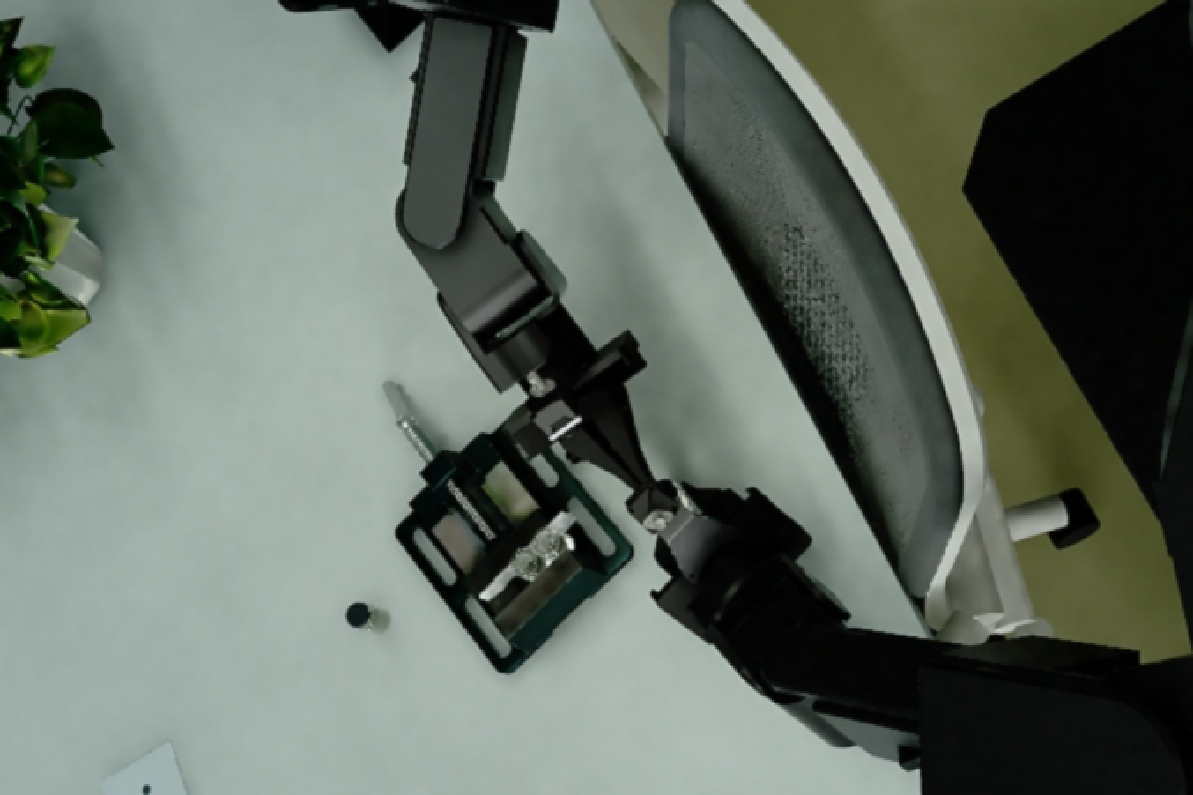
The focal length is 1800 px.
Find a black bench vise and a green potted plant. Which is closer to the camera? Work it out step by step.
Black bench vise: pixel (533, 610), depth ≈ 127.1 cm
Green potted plant: pixel (50, 305), depth ≈ 146.4 cm
Compare the depths: 127.1 < 146.4
Closer: black bench vise
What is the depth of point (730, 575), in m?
1.155
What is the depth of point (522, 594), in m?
1.277
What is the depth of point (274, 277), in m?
1.479
